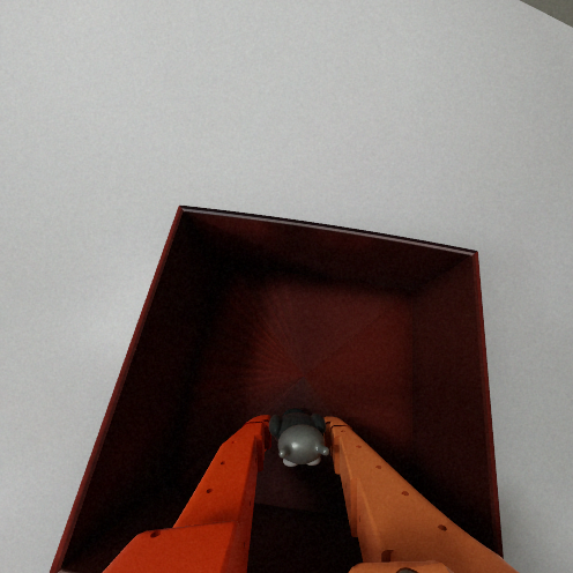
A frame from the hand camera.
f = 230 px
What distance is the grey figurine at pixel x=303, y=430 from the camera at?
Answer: 0.073m
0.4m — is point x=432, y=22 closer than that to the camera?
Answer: Yes
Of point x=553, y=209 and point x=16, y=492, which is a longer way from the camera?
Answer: Point x=553, y=209
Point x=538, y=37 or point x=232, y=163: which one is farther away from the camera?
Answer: Point x=538, y=37
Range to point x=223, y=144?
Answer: 0.182m
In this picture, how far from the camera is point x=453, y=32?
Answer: 0.228m
